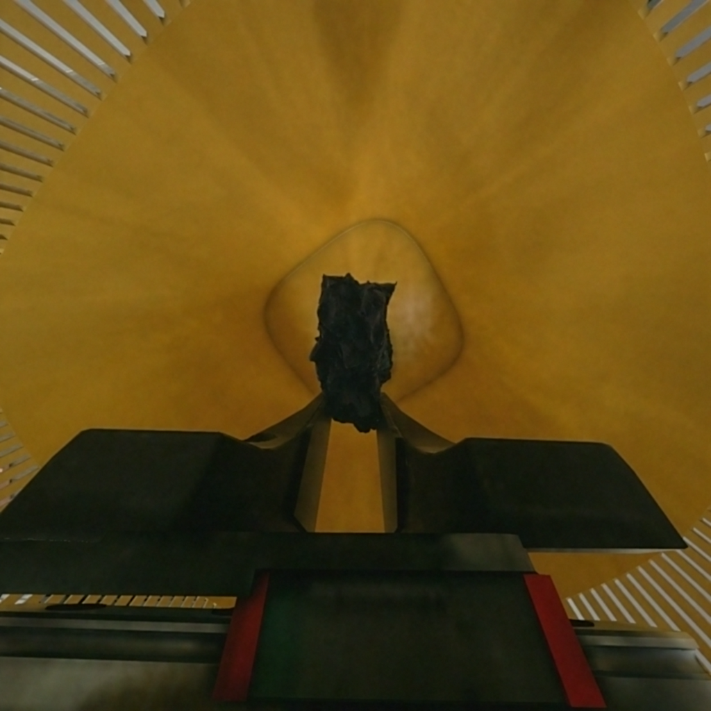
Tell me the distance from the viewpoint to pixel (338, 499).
Around 20.1 cm.
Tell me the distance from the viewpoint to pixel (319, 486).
Around 11.0 cm.
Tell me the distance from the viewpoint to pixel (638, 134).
Around 5.6 cm.
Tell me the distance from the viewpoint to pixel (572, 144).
Around 6.8 cm.
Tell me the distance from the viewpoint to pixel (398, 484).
Around 7.5 cm.
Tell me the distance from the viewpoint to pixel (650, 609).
Around 8.6 cm.
